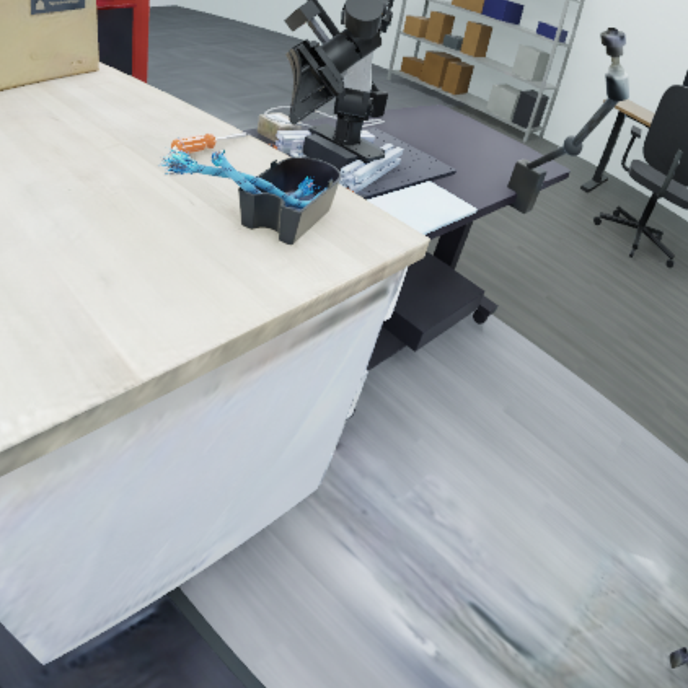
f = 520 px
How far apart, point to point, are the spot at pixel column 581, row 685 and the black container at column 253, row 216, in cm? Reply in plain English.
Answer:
139.8cm
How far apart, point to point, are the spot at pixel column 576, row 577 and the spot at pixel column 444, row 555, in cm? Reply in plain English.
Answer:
43.4cm
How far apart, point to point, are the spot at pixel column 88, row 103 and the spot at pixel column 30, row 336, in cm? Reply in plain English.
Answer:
74.6cm
